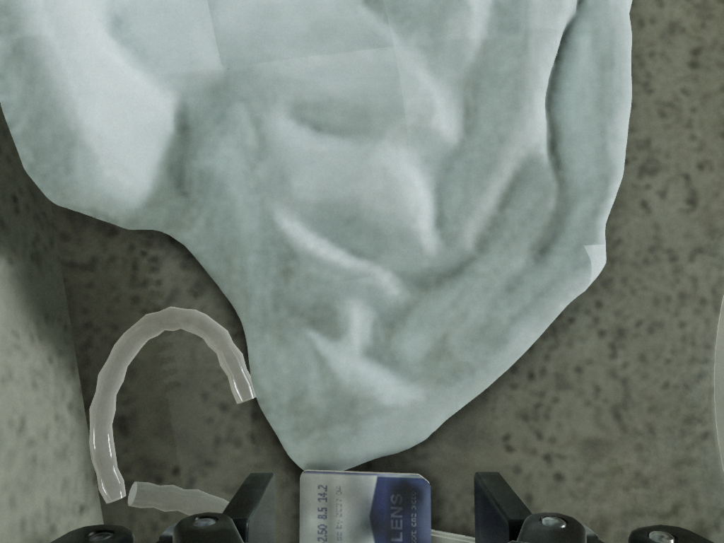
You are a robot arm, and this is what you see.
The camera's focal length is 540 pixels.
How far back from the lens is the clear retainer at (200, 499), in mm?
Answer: About 191 millimeters.
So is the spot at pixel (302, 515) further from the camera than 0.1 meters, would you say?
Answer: Yes
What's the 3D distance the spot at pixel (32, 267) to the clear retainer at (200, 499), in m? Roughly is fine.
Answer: Somewhere around 0.10 meters.
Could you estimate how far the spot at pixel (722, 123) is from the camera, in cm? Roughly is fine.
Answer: Maybe 21 centimeters.
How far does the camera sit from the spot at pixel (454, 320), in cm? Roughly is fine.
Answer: 18 centimeters, roughly.
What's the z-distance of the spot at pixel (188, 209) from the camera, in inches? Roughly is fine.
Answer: It's 7 inches away.
